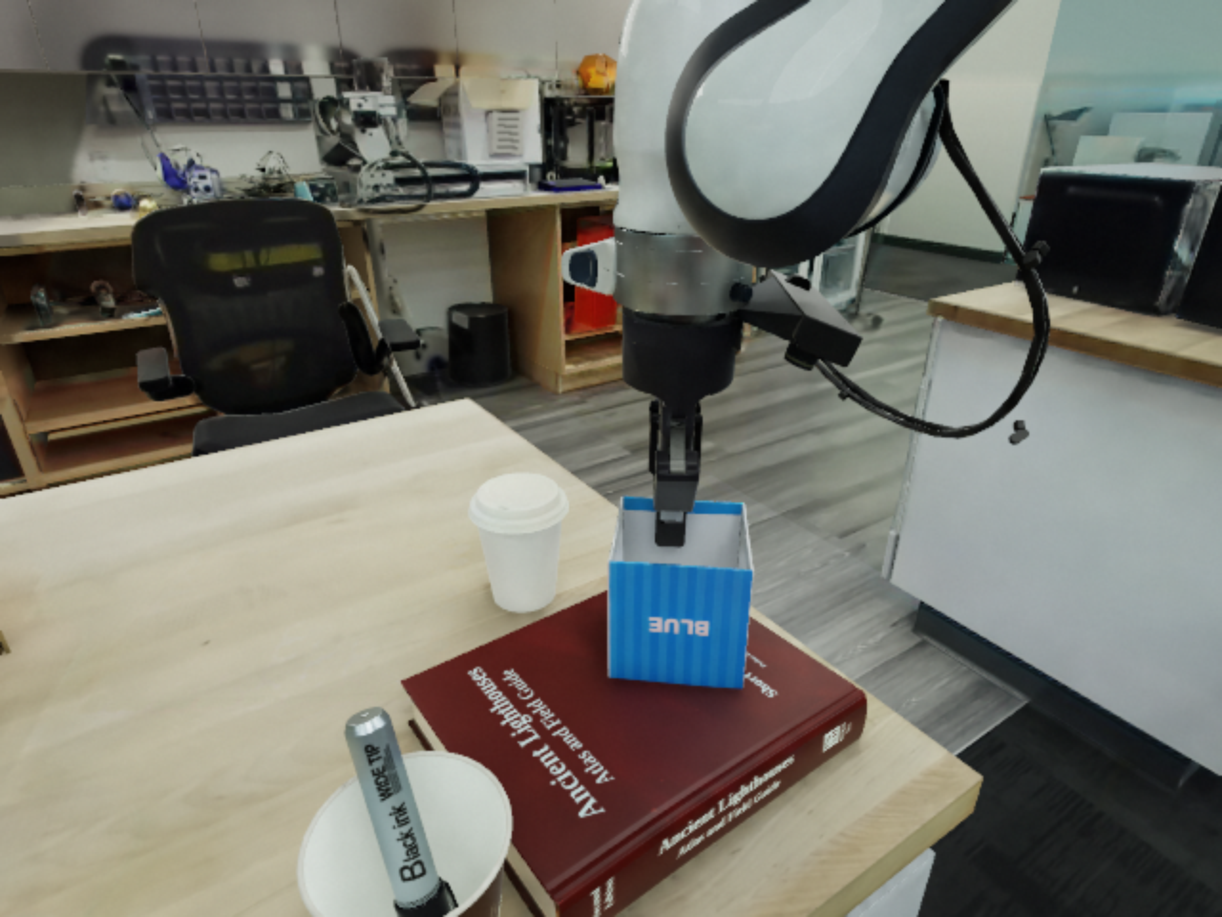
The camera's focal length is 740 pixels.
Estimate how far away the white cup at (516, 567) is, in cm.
61.5
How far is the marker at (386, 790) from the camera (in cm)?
33.7
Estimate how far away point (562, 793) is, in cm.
41.4
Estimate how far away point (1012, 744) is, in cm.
161.3
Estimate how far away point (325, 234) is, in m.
1.863
